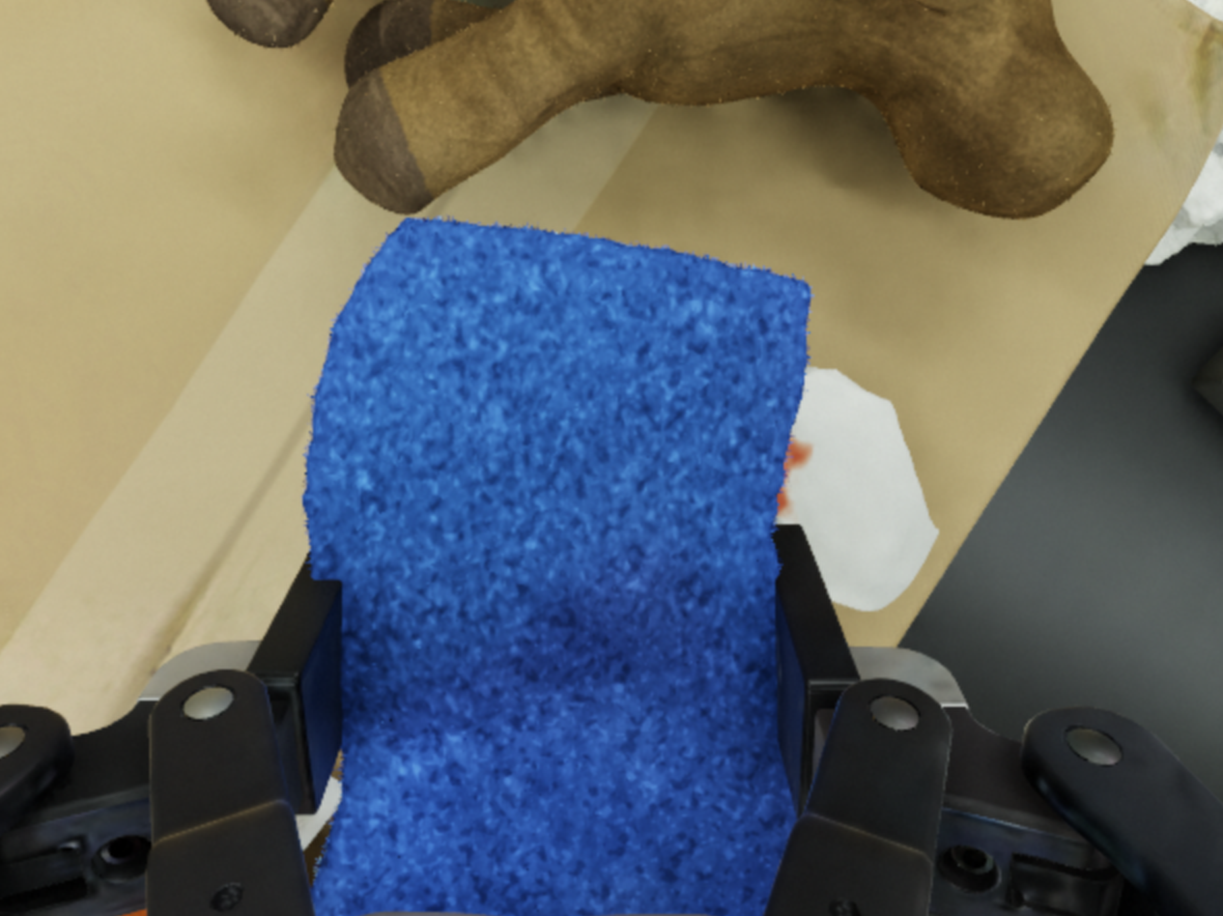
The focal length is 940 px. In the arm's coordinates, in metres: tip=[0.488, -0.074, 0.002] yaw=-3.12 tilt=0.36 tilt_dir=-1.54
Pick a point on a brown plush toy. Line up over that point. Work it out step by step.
Brown plush toy: at (436, 100)
Where the gripper would land: (572, 505)
Gap right in the image: about -0.032 m
Gap up in the image: about 0.094 m
Image right, in the arm's axes = (cos(yaw), sin(yaw)) = (cos(-3.12), sin(-3.12)) = (-1.000, -0.022)
Image up, in the arm's axes = (-sin(yaw), cos(yaw)) = (0.022, -1.000)
Move = gap right * image right + gap up * image up = -0.032 * (-1.000, -0.022) + 0.094 * (0.022, -1.000) = (0.034, -0.093) m
Goal = tip + move = (0.488, -0.074) + (0.034, -0.093) = (0.522, -0.167) m
Distance to move = sqrt(0.034^2 + (-0.093)^2) = 0.099 m
Lined up before the move (within 0.02 m)? 0.099 >= 0.02, so no
